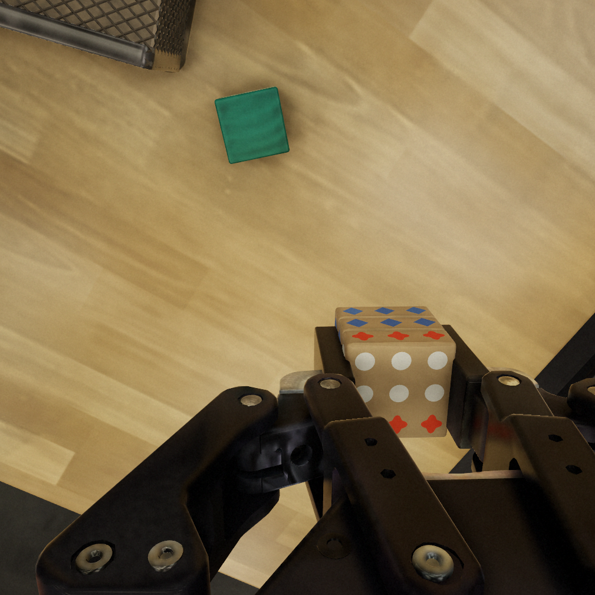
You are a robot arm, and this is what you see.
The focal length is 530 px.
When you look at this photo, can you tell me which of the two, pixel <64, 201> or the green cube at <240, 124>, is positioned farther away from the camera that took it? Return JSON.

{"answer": "pixel <64, 201>"}

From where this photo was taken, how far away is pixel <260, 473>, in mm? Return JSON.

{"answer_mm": 120}

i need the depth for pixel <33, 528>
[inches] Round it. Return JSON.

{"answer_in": 49}

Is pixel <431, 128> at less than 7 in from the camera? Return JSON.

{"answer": false}

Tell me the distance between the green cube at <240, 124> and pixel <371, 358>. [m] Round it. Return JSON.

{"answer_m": 0.12}

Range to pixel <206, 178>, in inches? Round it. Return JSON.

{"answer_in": 10}

